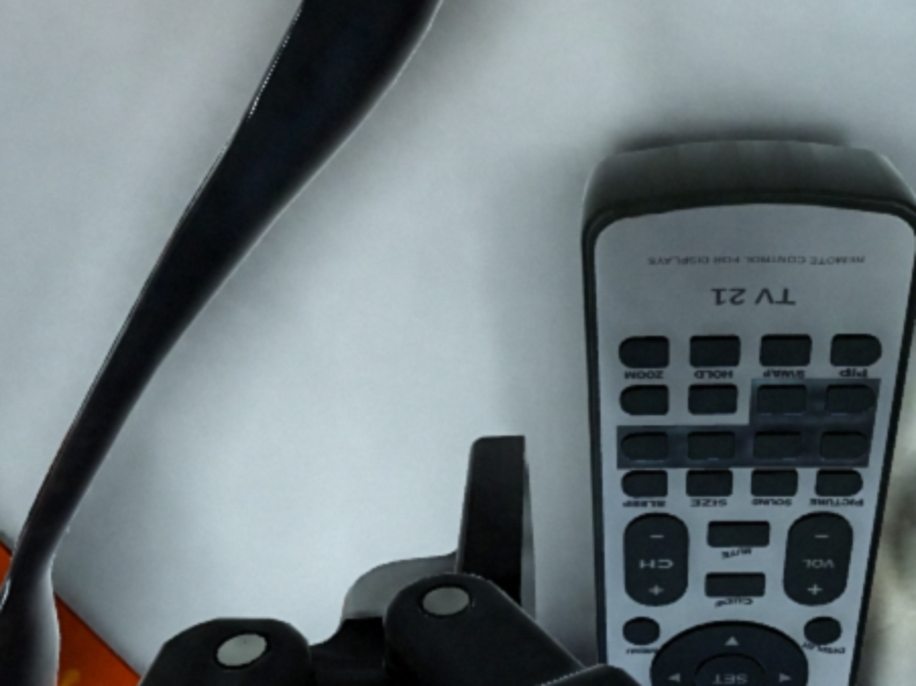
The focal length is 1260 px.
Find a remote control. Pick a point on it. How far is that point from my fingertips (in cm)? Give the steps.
Where the fingertips would meet: pixel (775, 460), depth: about 17.4 cm
Remote control: pixel (707, 369), depth: about 18.8 cm
Forward = object depth - fingertip depth = 18.8 - 17.4 = 1.4 cm
Right of the fingertips: about -0.9 cm
Down from the fingertips: about -1.4 cm
Distance = sqrt(forward^2 + right^2 + down^2) = sqrt(1.4^2 + (-0.9)^2 + (-1.4)^2) = 2.2 cm
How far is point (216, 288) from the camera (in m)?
0.17
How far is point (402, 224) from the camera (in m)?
0.19
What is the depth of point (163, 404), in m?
0.21
